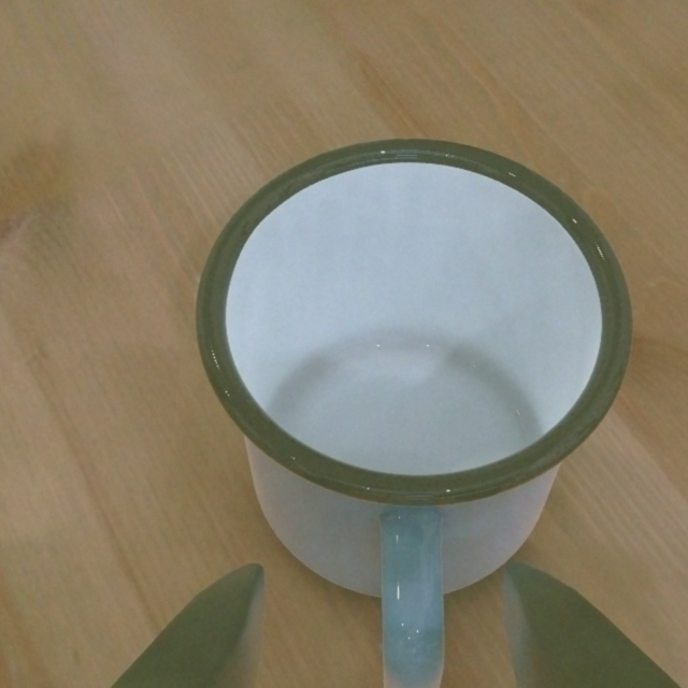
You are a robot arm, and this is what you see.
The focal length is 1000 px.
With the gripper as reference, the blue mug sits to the right.
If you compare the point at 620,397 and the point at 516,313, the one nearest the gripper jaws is the point at 516,313.
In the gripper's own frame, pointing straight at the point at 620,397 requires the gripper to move up.
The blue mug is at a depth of 0.286 m.
